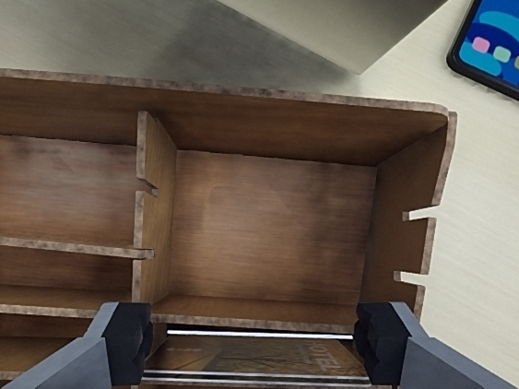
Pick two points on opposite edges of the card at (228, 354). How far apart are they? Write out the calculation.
True size ≈ 8.5 cm
Edges: (153, 352), (355, 359)
Apparent size = √((355 - 153)² + (359 - 352)²) = 202 px
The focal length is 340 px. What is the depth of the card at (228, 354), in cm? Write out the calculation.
Distance = focal length × true size / apparent size = 340 × 8.5 / 202 = 14.3 cm
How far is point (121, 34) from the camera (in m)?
0.26
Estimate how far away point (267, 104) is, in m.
0.10
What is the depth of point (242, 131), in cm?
13.0
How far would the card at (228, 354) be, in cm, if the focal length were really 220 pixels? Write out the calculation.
Distance = focal length × true size / apparent size = 220 × 8.5 / 202 = 9.3 cm
